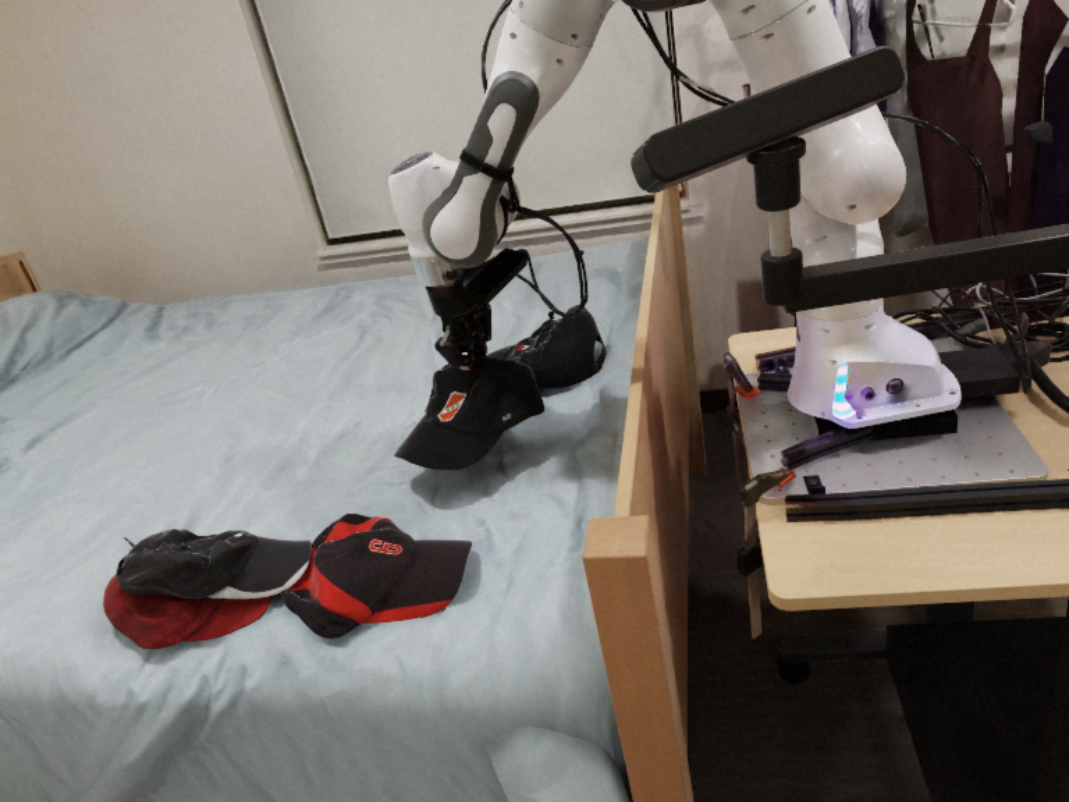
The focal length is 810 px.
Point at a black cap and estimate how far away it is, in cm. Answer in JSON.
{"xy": [485, 403], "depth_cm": 125.6}
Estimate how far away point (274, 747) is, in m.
1.066
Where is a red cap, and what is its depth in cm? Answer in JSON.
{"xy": [153, 611], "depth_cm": 107.8}
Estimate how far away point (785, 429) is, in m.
1.188
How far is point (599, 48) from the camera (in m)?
2.398
